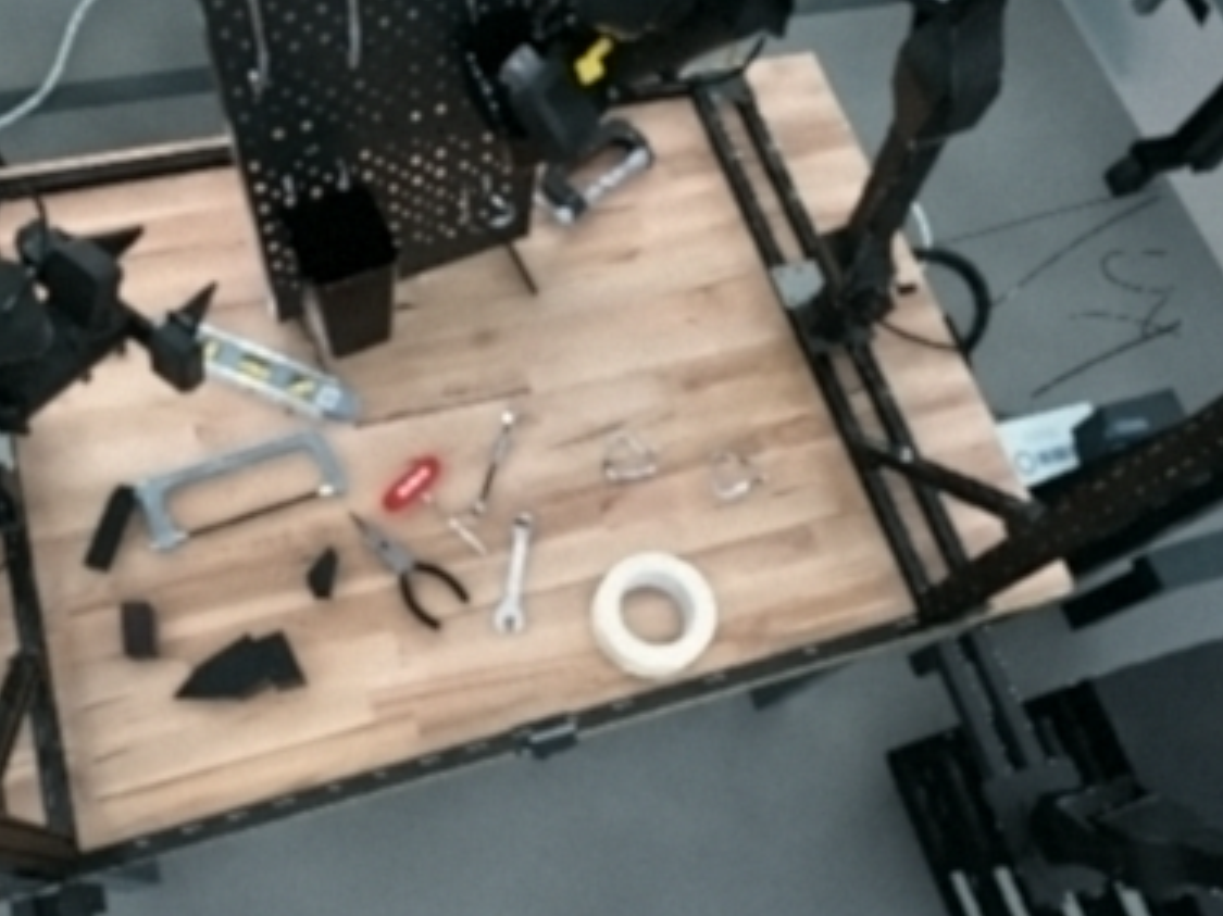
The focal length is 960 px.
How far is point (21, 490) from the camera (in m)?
0.954
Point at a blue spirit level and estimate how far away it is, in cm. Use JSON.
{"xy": [265, 383], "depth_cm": 101.2}
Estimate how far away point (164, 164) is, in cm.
108.4
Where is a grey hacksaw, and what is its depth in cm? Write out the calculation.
Pixel: (115, 529)
Edges: (91, 535), (332, 455)
Apparent size = √((332 - 91)² + (535 - 455)²) = 254 px
Real size ≈ 24.5 cm
Distance from the camera = focal length × real size / apparent size = 960 × 24.5 / 254 = 92.6 cm
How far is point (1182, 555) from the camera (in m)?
1.562
